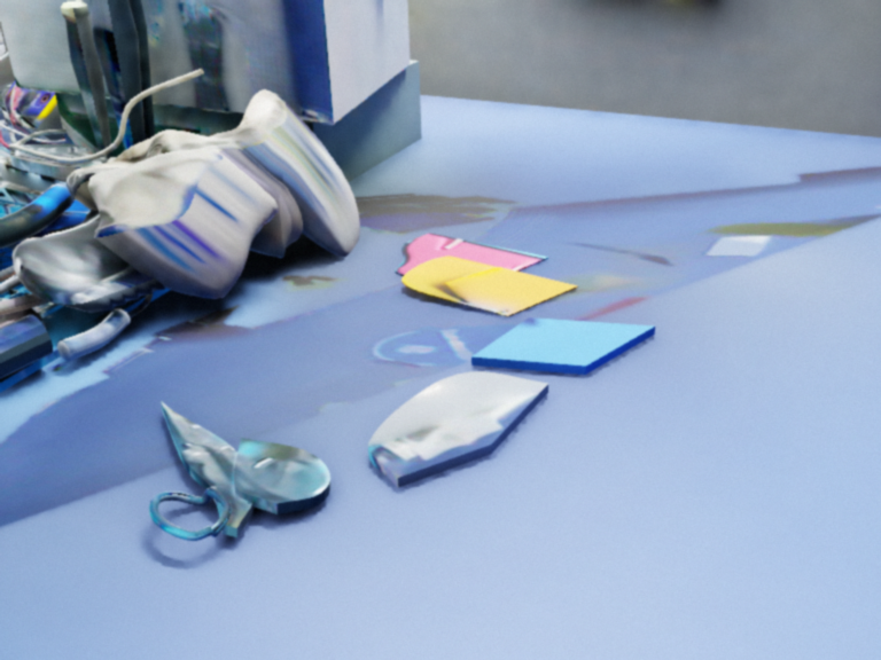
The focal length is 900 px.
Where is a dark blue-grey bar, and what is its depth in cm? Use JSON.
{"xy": [23, 338], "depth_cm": 35.0}
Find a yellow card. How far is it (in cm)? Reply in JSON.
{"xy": [505, 299], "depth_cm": 40.8}
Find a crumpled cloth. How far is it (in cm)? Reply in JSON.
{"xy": [217, 207], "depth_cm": 40.0}
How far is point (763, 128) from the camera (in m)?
0.64
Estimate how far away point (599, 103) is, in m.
0.70
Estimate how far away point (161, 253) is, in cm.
38.4
